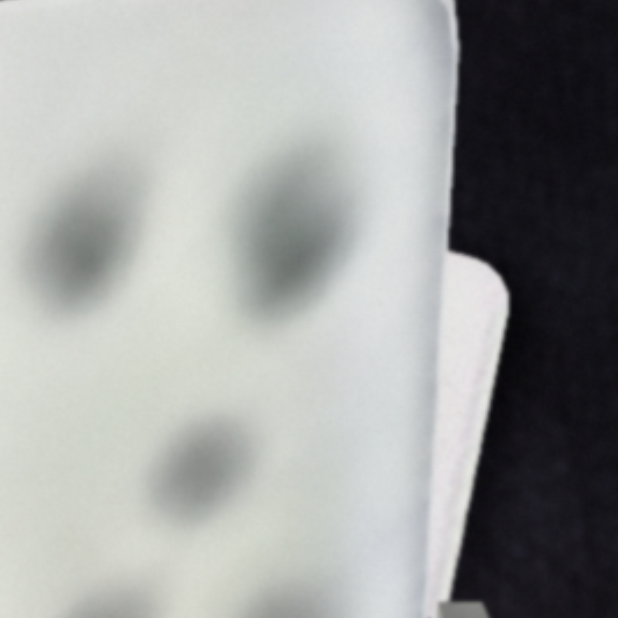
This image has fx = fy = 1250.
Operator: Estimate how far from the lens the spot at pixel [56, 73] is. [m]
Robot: 0.095 meters
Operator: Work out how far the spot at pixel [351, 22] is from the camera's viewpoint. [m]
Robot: 0.096 meters
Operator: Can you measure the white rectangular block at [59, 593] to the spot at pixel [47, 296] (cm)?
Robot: 2.5 centimeters
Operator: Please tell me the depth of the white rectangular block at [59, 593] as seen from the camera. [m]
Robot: 0.100 meters
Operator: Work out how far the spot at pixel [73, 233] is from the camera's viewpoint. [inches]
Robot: 3.8 inches
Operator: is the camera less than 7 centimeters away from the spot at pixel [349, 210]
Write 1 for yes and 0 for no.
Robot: 0
